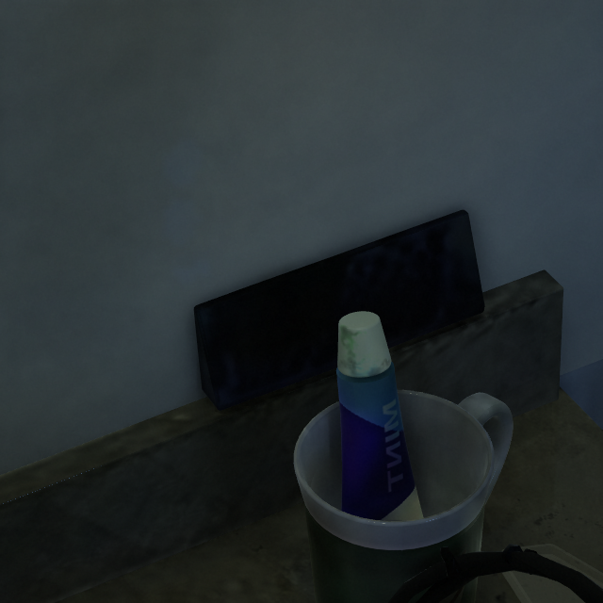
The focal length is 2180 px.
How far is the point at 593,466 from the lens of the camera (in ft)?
3.731

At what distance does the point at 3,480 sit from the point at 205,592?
4.70 inches

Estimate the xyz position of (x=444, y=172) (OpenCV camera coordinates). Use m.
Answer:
(0.070, -0.063, 1.069)

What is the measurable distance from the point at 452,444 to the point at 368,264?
0.104 meters

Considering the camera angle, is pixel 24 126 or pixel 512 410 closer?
pixel 24 126

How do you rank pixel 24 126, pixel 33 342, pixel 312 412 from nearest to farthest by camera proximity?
pixel 24 126
pixel 33 342
pixel 312 412

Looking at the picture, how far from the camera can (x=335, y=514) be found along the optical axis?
963 mm

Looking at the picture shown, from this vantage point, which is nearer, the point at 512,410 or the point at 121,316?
the point at 121,316

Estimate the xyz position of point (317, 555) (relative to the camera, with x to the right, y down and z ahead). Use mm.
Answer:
(7, 117, 1004)

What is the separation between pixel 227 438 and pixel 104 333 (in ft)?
0.299

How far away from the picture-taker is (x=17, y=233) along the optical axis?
0.966 m

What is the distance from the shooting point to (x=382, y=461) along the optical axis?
1010mm

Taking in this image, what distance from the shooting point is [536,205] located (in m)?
1.113

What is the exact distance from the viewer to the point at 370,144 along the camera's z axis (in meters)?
1.036

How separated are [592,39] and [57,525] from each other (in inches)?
13.84

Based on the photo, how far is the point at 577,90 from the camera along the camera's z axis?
108.1cm

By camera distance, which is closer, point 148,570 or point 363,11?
point 363,11

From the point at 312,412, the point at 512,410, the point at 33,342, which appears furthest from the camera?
the point at 512,410

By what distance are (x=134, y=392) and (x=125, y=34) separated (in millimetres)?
197

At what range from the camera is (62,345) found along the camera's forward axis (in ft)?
3.327

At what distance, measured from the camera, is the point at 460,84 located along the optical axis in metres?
1.042

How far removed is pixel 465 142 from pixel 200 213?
0.144m

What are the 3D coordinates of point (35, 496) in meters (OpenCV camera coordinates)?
(-0.126, 0.092, 1.029)
